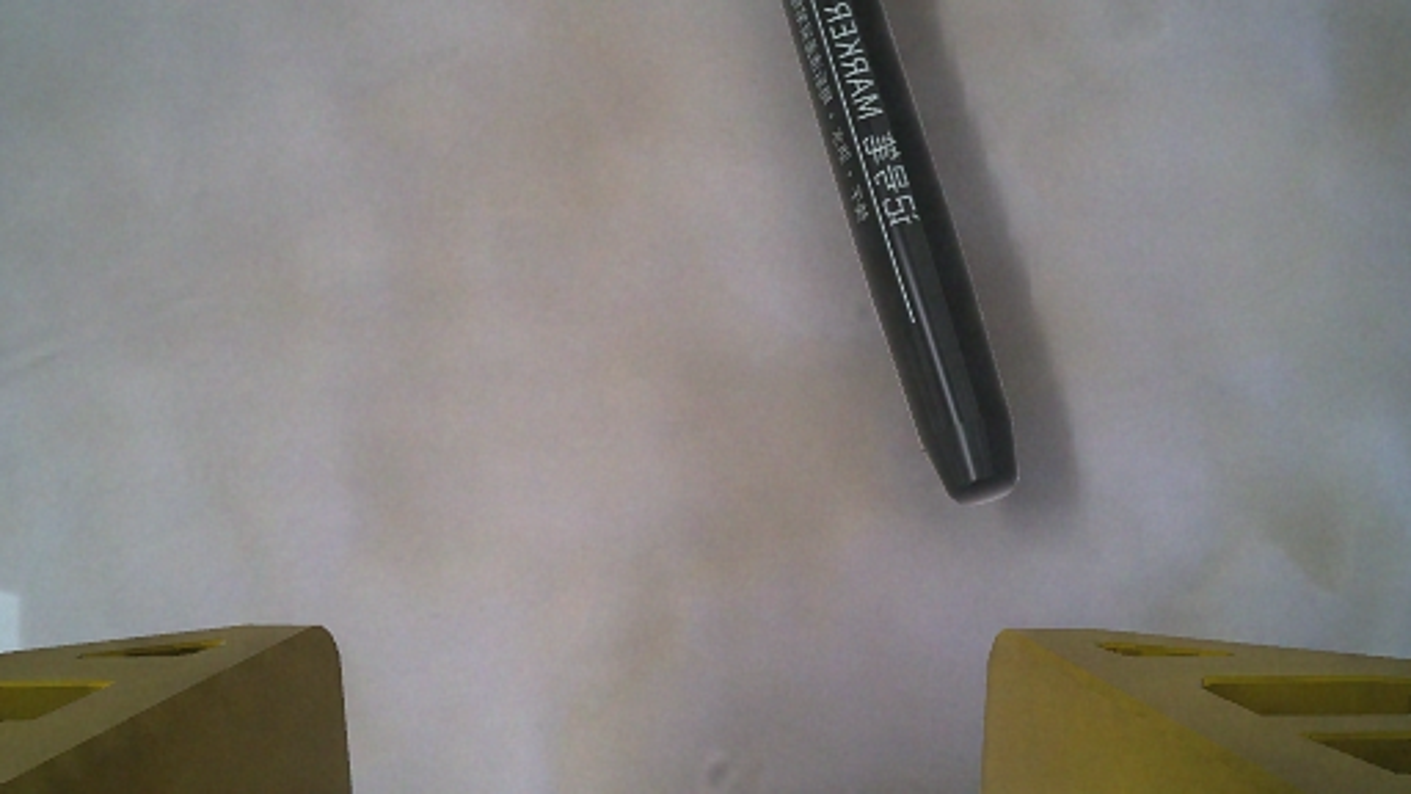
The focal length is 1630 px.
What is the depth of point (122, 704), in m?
0.07
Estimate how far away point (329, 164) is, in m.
0.19
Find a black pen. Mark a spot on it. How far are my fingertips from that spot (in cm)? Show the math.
Where the fingertips would meet: at (664, 727), depth ≈ 9.7 cm
Black pen: at (877, 114), depth ≈ 16.7 cm
Forward = object depth − fingertip depth = 16.7 − 9.7 = 7.0 cm
Right of the fingertips ≈ 2.0 cm
Down from the fingertips ≈ -4.8 cm
Distance = √(forward² + right² + down²) = √(7.0² + 2.0² + (-4.8)²) = 8.7 cm
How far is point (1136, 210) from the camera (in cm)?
18.7
